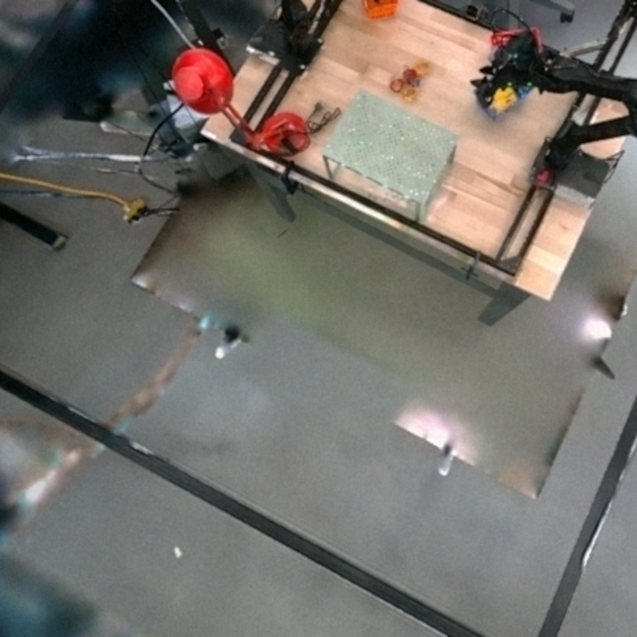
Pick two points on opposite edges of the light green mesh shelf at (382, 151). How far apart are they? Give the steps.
True span ≈ 35.9 cm
Endpoints: (335, 128), (442, 180)
Apparent span = √((442 - 335)² + (180 - 128)²) = 119 px
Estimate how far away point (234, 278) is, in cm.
222.8
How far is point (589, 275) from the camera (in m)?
2.168
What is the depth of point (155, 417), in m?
2.126
